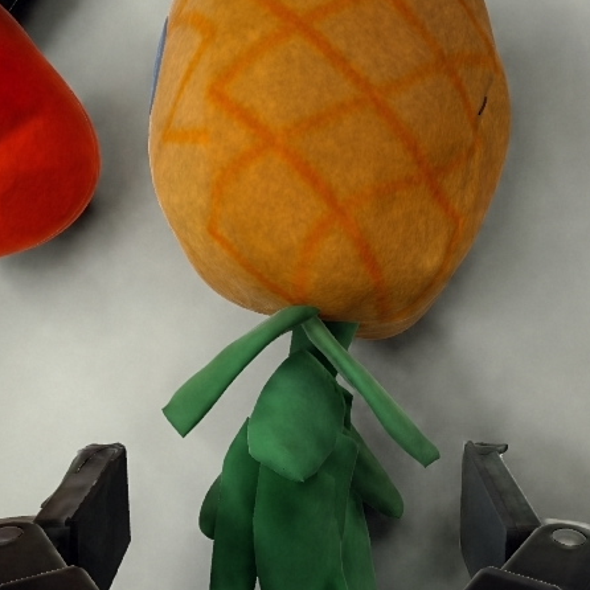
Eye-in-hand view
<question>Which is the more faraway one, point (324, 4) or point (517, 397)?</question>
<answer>Point (517, 397).</answer>
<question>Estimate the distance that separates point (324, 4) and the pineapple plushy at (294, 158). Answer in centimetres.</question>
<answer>3.0cm.</answer>
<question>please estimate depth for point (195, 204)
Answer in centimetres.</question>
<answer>16.3cm.</answer>
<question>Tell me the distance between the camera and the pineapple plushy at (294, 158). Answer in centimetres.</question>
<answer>15.0cm.</answer>
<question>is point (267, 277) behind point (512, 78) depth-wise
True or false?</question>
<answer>False.</answer>
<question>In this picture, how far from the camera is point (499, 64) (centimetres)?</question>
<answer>18.0cm.</answer>
